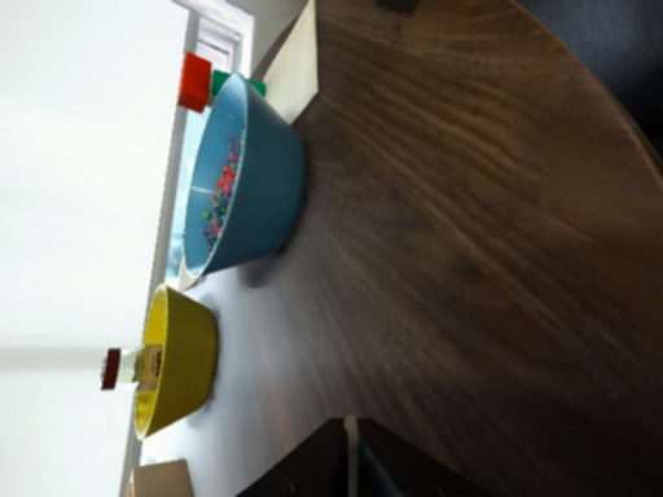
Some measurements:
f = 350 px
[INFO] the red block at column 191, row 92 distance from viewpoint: 40 cm
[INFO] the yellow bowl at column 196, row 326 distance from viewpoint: 39 cm
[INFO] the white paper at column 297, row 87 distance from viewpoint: 34 cm
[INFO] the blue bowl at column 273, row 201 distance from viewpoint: 26 cm
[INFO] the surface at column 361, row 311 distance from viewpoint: 20 cm
